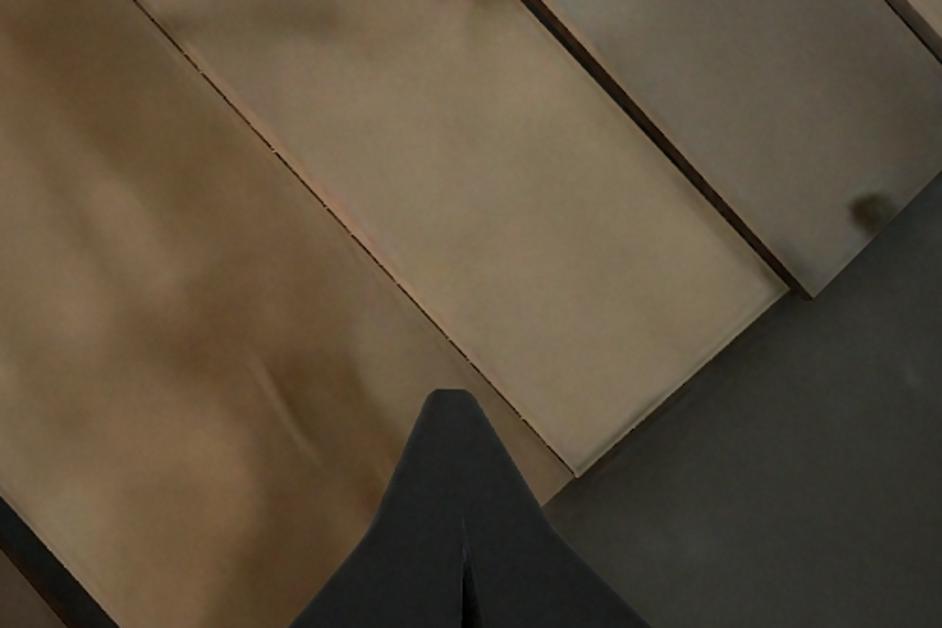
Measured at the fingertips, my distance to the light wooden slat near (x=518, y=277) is 3.5 inches.
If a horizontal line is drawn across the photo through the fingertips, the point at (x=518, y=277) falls above it.
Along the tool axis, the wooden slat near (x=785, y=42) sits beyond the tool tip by 4.3 inches.
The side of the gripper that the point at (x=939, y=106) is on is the right.
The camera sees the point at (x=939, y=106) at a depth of 8.5 inches.
